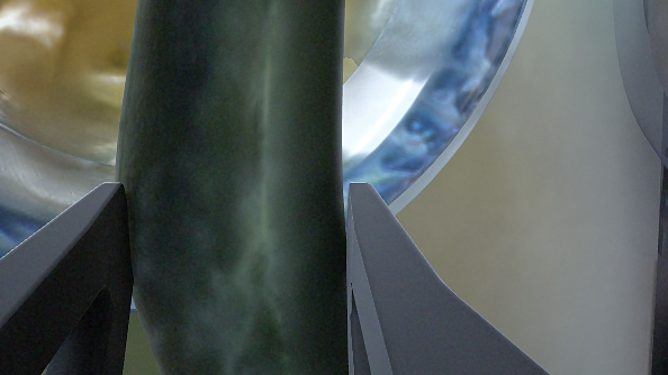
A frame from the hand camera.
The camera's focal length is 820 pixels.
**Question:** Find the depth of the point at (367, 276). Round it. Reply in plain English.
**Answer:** In this image, the depth of the point at (367, 276) is roughly 8 cm.

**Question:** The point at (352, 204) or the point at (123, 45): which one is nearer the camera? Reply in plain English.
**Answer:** From the camera's viewpoint, the closer of the point at (352, 204) and the point at (123, 45) is the point at (352, 204).

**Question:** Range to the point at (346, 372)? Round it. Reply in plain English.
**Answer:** As far as I can tell, the point at (346, 372) is 12 cm from the camera.

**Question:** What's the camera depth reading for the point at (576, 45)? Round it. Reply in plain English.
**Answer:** Relative to the camera, the point at (576, 45) sits at a depth of 35 cm.

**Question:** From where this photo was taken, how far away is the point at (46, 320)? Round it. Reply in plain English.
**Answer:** Seen from the camera, the point at (46, 320) lies at a depth of 8 cm.

